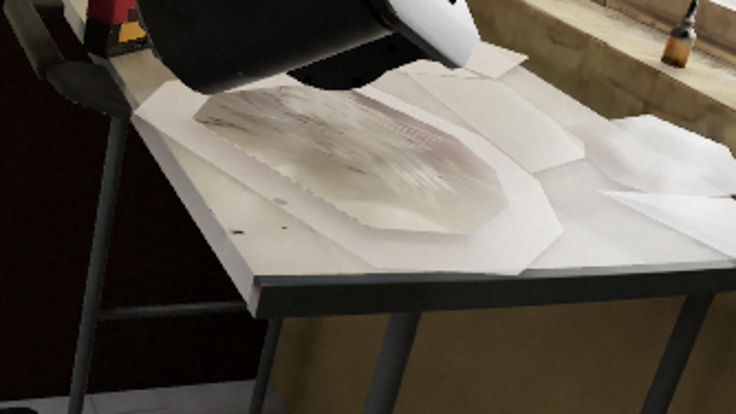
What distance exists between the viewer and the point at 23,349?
174.6 centimetres

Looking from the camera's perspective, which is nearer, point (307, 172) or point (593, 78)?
point (307, 172)

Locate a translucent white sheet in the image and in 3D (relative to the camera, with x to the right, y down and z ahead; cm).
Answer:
(624, 159), at (24.6, -4.5, 93.4)

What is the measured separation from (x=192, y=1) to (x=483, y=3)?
1.007 m

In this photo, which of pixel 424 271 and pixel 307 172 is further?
pixel 307 172

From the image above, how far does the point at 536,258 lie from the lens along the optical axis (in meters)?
0.711

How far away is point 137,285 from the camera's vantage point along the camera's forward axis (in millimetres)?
1783

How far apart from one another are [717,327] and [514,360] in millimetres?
350

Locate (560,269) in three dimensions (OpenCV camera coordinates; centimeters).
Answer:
(13.8, 4.5, 70.2)

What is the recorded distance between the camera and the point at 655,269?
74.1 centimetres

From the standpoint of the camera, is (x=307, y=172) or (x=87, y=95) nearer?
(x=307, y=172)

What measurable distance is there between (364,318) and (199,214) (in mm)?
1021

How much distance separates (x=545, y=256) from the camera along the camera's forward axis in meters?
0.718

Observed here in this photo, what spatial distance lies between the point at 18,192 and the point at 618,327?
0.976 m

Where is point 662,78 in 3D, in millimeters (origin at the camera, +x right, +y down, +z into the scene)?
(332, -145, 1095)

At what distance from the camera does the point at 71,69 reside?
869 mm

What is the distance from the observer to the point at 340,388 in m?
1.754

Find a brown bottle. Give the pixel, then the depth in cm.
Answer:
(682, 51), 113.1 cm

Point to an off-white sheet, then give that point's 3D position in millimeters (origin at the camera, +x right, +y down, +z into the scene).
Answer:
(494, 104), at (134, -108, 1031)

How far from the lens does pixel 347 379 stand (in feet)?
5.687
